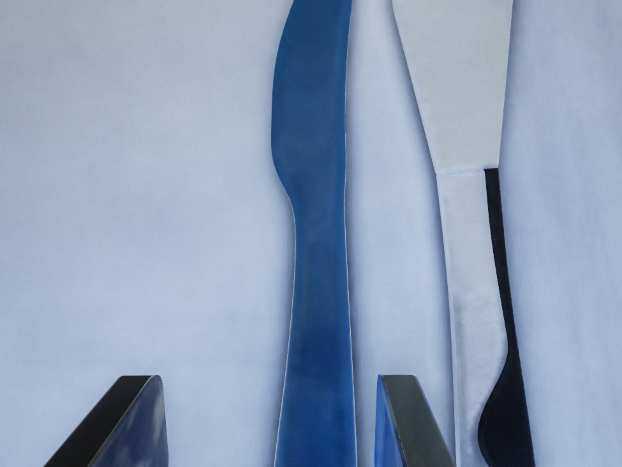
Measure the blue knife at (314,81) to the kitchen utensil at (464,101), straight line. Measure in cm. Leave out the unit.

4.1

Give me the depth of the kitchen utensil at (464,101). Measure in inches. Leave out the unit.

4.2

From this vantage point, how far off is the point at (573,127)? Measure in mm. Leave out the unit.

111

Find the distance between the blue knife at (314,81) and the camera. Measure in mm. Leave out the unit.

114

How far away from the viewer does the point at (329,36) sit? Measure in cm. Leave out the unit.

11.4

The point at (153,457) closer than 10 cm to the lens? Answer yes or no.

yes

